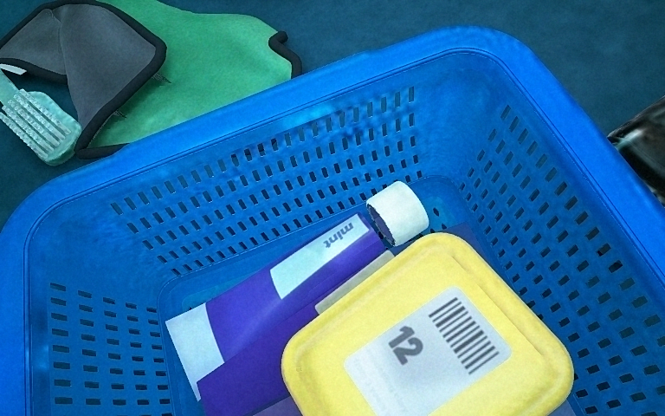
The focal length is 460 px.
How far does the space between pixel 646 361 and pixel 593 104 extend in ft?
0.62

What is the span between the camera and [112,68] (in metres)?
0.37

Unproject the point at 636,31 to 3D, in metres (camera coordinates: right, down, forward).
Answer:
(0.216, -0.125, 0.329)

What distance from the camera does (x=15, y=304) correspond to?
0.664 feet

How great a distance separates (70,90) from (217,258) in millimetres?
223

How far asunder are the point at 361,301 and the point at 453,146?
0.425 feet

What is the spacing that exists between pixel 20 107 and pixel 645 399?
0.44 meters

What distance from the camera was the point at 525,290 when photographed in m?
0.26

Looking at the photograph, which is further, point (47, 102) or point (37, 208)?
point (47, 102)

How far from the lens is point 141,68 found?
364mm

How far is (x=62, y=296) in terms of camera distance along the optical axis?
21.8 cm

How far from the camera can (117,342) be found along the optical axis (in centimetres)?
28.6

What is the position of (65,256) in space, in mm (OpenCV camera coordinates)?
(-133, 24, 231)

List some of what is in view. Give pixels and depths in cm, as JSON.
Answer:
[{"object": "light green cleaning brush", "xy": [58, 142], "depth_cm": 35.5}, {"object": "blue basket", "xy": [441, 67], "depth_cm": 23.1}]

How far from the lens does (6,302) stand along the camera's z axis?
203 mm

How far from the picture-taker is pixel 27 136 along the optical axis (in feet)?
1.17

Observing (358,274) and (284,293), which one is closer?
(358,274)

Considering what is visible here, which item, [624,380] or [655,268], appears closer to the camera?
[655,268]
